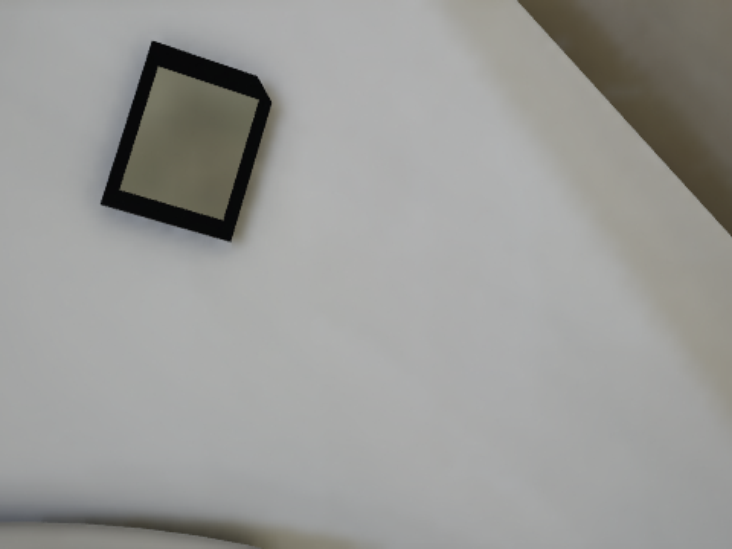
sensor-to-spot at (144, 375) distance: 13.8 cm
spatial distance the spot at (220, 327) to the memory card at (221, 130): 3.7 cm
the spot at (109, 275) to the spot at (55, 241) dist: 1.1 cm
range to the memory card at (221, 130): 14.0 cm
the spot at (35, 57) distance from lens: 13.6 cm
